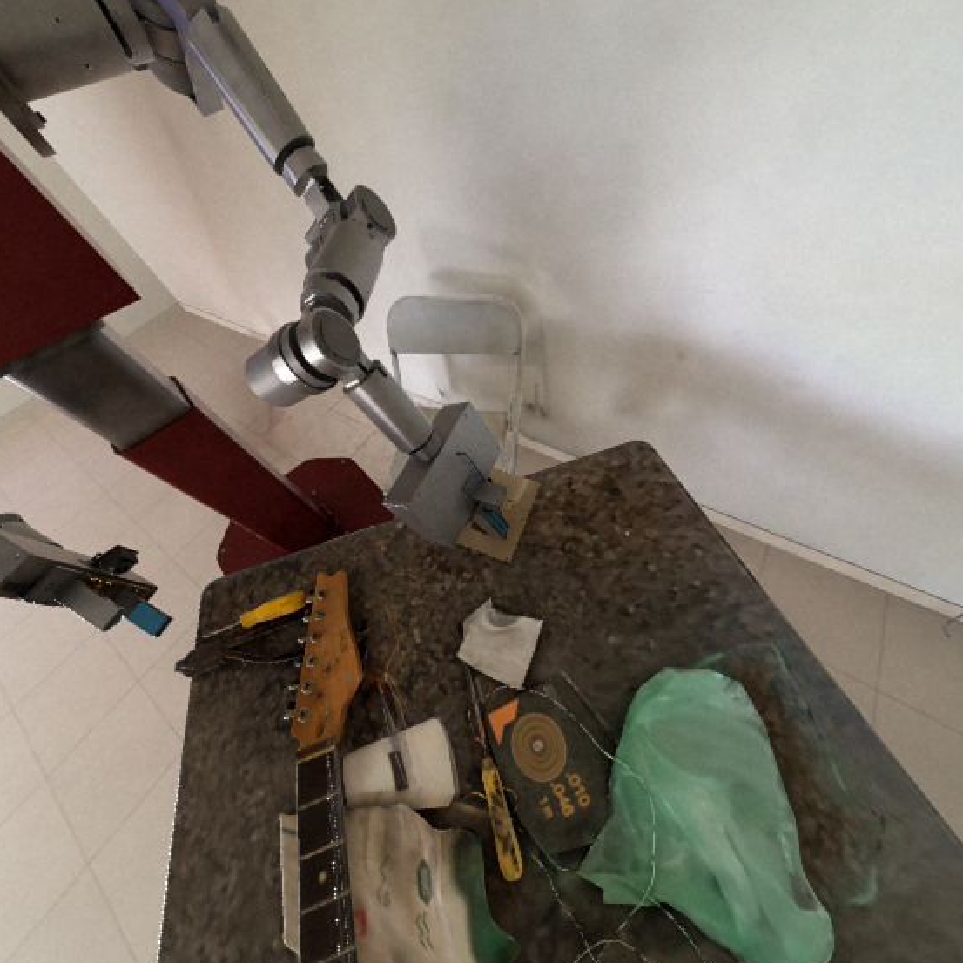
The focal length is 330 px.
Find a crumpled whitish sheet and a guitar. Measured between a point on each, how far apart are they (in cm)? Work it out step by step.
Crumpled whitish sheet: pixel (483, 639), depth ≈ 40.1 cm
Guitar: pixel (331, 676), depth ≈ 37.7 cm
Gap in the image plane ≈ 17.6 cm
Depth gap = 40.1 - 37.7 = 2.4 cm
Total distance = sqrt(gap in the image plane^2 + depth gap^2) = sqrt(17.6^2 + 2.4^2) = 17.8 cm
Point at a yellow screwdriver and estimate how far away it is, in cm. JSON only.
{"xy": [507, 852], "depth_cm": 30.8}
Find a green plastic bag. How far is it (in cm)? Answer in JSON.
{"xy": [749, 911], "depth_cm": 26.4}
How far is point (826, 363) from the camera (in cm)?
69.1
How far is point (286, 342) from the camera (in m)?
0.261
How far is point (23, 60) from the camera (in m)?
0.321
